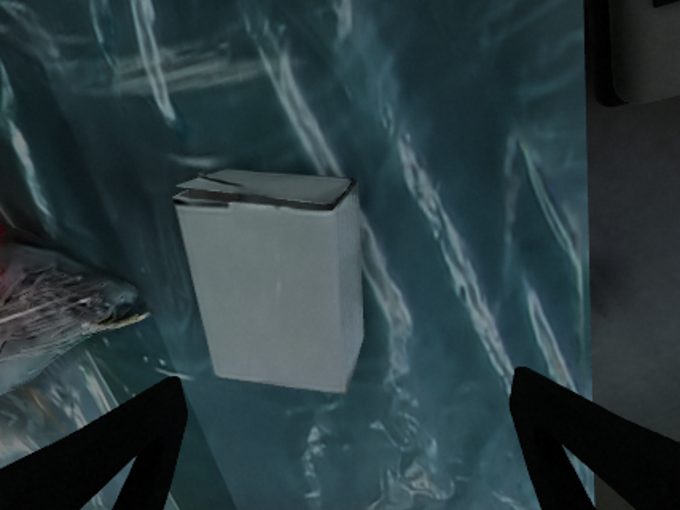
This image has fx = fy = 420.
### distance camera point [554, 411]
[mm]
90

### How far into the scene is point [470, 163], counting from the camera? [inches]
9.0

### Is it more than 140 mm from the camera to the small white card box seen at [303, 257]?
Yes.

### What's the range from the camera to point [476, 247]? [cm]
24.7

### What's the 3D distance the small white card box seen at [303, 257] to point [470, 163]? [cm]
10.5

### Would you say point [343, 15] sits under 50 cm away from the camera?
Yes.

